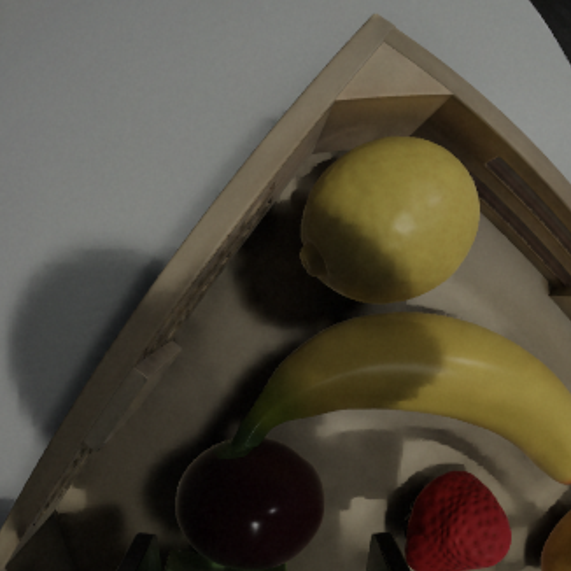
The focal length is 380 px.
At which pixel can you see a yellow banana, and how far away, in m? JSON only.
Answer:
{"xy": [422, 365], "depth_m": 0.115}

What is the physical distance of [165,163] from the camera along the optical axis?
148 mm

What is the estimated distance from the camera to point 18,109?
0.142m

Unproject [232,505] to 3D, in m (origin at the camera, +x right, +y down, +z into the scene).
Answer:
(-0.015, 0.066, 0.101)

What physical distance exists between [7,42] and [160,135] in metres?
0.120

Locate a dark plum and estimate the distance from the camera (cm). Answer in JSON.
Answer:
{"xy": [235, 498], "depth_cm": 10.2}

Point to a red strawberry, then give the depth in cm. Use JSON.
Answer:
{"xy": [440, 549], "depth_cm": 11.6}

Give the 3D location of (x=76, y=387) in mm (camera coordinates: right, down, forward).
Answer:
(-91, 45, 146)

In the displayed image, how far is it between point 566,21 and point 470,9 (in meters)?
1.543

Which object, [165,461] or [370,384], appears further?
[165,461]

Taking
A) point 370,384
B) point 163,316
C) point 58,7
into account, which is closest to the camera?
point 163,316

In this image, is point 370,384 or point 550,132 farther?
point 550,132

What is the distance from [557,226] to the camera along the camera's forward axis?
4.88 inches

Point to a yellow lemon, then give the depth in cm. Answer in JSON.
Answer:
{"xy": [408, 198], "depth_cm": 9.5}

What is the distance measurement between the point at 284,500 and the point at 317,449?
4.5 cm

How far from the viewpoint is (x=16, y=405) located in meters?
0.144

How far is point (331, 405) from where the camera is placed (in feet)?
0.393

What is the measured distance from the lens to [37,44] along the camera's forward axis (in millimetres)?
141

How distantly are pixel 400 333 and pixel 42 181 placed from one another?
0.160m

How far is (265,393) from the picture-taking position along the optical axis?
123 mm

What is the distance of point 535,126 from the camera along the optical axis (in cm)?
16.0
